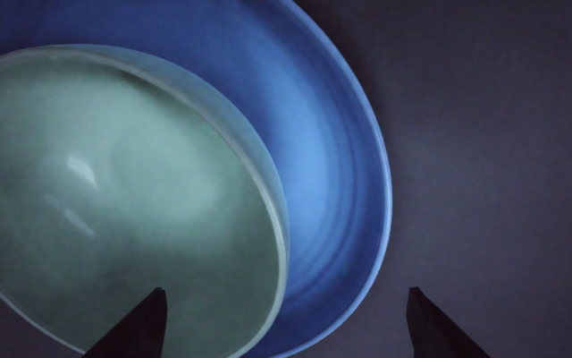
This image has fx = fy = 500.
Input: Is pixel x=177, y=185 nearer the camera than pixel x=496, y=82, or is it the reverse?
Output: Pixel x=496, y=82.
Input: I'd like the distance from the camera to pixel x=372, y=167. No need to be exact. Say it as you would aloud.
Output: Nineteen centimetres.
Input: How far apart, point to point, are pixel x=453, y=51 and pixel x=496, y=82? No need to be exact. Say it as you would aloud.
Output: Two centimetres.
